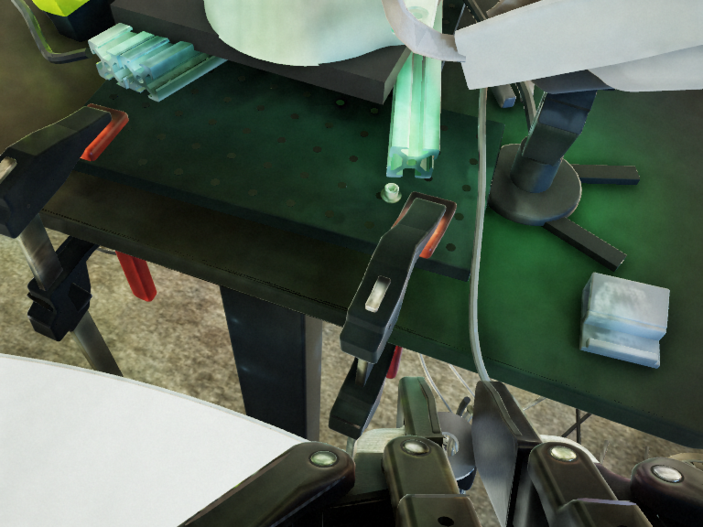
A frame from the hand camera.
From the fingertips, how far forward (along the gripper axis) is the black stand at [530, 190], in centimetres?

about 24.5 centimetres

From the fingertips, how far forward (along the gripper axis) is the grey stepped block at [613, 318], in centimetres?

about 17.2 centimetres

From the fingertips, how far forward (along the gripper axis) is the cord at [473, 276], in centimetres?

about 17.7 centimetres

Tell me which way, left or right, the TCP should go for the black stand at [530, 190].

right

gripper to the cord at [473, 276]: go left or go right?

right

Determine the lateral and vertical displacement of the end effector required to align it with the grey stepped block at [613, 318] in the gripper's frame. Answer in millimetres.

right by 121 millimetres, down by 30 millimetres

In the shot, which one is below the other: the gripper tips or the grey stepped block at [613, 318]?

the gripper tips

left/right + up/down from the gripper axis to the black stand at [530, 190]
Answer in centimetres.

right by 9.2 centimetres, up by 3.4 centimetres

